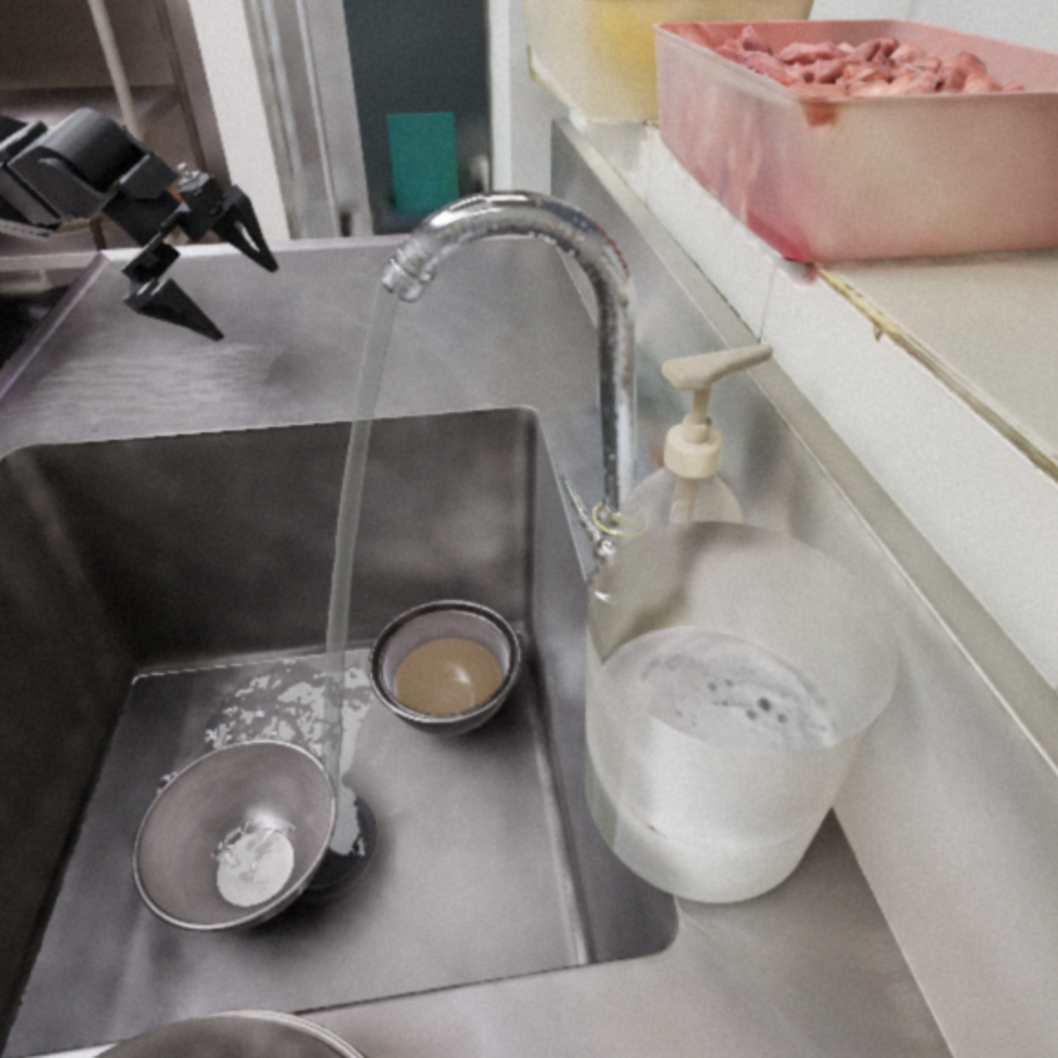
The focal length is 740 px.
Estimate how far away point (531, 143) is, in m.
1.768
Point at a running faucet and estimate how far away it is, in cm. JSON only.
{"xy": [495, 210], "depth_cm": 37.5}
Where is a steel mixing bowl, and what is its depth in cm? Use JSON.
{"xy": [188, 892], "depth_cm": 68.6}
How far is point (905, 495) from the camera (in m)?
0.373
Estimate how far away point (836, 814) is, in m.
0.421
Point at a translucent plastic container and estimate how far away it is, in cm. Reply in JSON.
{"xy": [717, 677], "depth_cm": 42.2}
